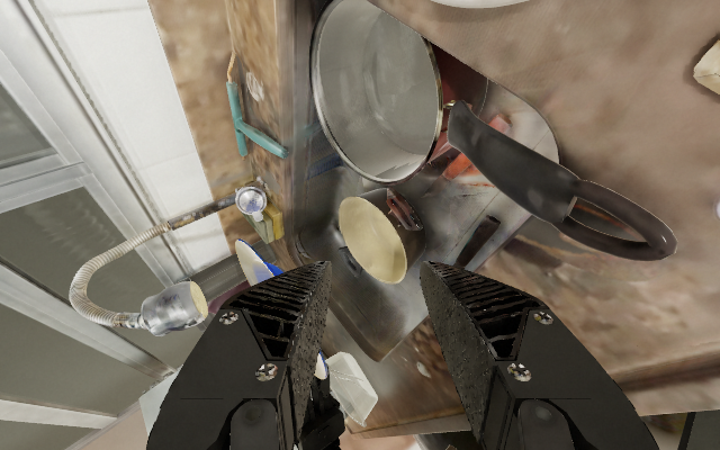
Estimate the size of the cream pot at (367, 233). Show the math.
Actual size: about 16.9 cm
Opposite edges: (381, 281), (383, 187)
Size in the image = sqrt((383 - 381)^2 + (281 - 187)^2) = 94 px
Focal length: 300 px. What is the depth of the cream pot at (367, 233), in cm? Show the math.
Distance from the camera = focal length * actual size / size in the image = 300 * 16.9 / 94 = 53.9 cm
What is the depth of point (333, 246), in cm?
72.5
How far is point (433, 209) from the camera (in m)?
0.460
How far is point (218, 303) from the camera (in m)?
0.844
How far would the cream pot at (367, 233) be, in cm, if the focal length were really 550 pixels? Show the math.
Distance from the camera = focal length * actual size / size in the image = 550 * 16.9 / 94 = 98.9 cm
